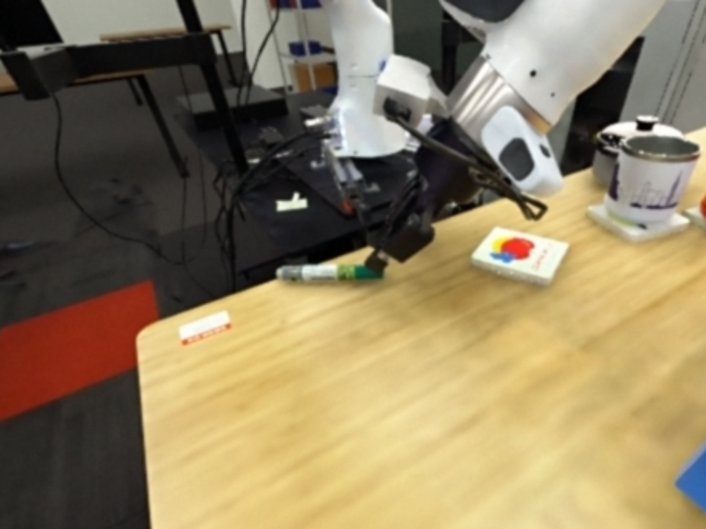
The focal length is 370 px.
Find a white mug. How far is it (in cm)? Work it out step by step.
Location: (666, 174)
Endpoints: (637, 224), (666, 134)
Apparent size = sqrt((666 - 637)^2 + (224 - 134)^2) = 95 px
True size ≈ 12.8 cm
Depth = focal length * true size / apparent size = 370 * 12.8 / 95 = 49.9 cm
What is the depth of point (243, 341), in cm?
39.2
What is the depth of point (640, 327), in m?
0.379
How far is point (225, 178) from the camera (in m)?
0.896
